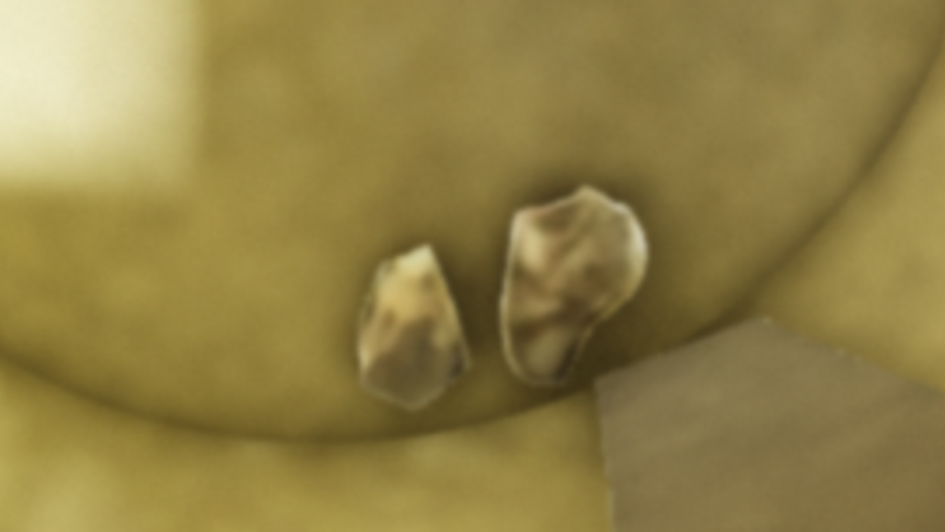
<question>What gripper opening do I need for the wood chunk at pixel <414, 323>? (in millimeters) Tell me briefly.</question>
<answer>Approximately 20mm.</answer>
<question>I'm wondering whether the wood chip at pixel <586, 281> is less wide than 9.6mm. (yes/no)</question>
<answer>no</answer>
